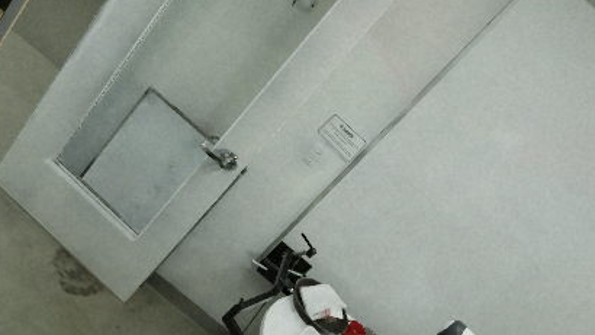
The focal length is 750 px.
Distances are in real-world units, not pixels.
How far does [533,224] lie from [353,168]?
2.699ft

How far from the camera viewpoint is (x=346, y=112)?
336.9 centimetres

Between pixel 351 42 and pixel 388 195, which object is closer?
pixel 351 42

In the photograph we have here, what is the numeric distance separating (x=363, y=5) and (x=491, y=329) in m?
1.693

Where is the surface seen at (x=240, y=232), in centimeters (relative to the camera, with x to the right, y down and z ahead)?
(-28.3, 32.2, 369.0)

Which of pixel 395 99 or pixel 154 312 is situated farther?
pixel 154 312

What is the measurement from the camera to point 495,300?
3.570 meters

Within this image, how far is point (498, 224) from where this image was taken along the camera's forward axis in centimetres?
342.7

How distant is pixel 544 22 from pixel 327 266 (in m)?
1.456

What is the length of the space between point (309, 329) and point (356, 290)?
52.0 cm

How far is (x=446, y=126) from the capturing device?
330.6 cm

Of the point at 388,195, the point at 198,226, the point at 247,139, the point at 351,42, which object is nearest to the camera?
the point at 351,42

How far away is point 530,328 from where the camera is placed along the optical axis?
3.590m

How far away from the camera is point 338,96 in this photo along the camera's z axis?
334.8cm

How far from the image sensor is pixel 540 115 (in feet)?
10.560

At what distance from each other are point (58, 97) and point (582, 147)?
2300 millimetres

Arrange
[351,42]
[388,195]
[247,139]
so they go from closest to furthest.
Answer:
1. [351,42]
2. [247,139]
3. [388,195]

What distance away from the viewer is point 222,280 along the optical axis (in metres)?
3.813

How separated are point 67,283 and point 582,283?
7.803ft

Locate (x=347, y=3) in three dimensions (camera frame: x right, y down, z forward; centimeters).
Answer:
(19.0, -63.1, 296.0)

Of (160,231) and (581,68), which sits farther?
(160,231)

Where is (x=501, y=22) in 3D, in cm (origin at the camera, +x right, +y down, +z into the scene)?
(81.0, -57.7, 311.0)

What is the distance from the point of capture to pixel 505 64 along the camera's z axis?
3168 millimetres
